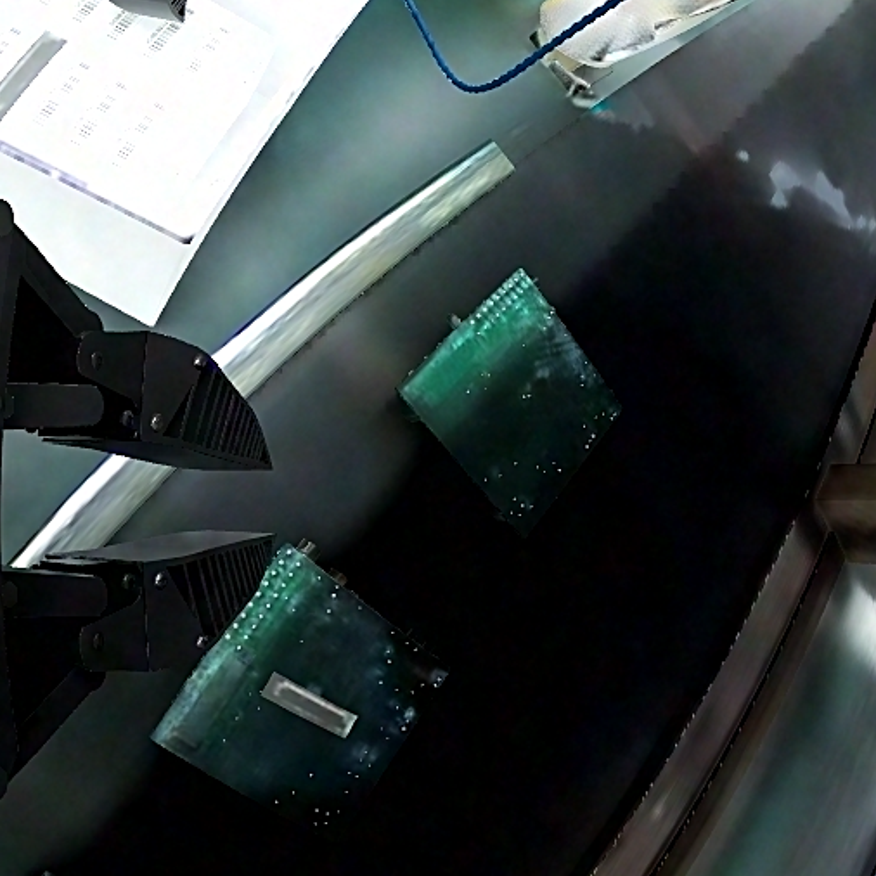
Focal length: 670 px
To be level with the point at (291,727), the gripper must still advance 2.4 inches.
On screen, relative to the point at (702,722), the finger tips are higher.
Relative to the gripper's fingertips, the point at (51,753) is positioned 3.9 inches left, 3.9 inches down and 0.6 inches forward.
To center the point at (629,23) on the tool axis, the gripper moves 5.1 inches right and 9.7 inches up.
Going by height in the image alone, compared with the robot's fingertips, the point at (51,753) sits lower.
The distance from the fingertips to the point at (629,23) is 12.0 inches.
